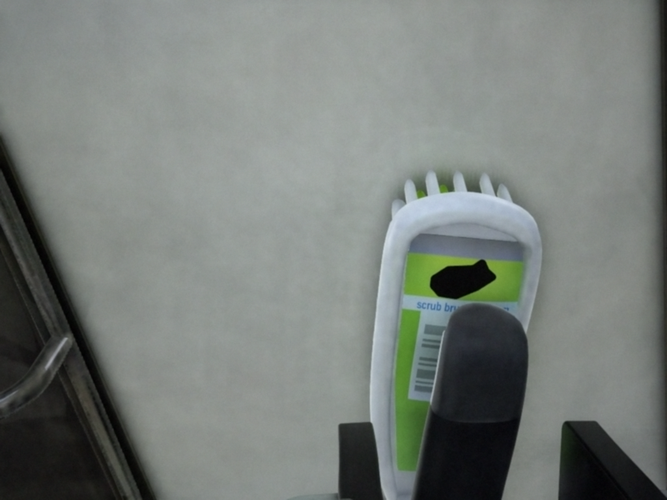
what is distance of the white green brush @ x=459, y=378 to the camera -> ~16.0 cm.
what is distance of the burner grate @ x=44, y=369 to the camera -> ~21.3 cm.
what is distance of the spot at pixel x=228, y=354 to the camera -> ~23.9 cm.
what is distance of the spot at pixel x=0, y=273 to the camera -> ~24.6 cm.
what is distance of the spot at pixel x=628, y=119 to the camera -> ~20.5 cm.
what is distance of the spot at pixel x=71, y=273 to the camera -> ~22.6 cm.
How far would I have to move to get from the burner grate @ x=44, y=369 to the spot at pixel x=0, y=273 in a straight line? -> ~4.9 cm.
